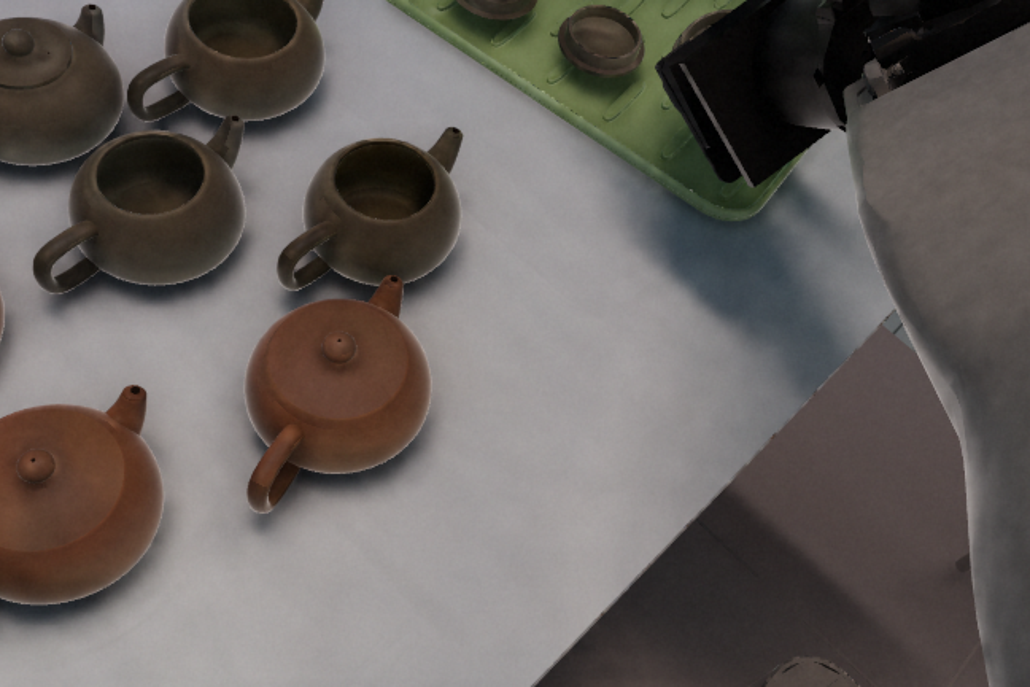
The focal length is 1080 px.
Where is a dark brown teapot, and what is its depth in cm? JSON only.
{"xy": [406, 190], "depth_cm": 55.7}
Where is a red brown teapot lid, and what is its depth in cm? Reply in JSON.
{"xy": [364, 347], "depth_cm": 45.9}
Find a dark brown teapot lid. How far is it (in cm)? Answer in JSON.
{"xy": [38, 45], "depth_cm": 50.8}
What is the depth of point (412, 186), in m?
0.557
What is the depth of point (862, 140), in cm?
30.9
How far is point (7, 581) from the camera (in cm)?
39.8
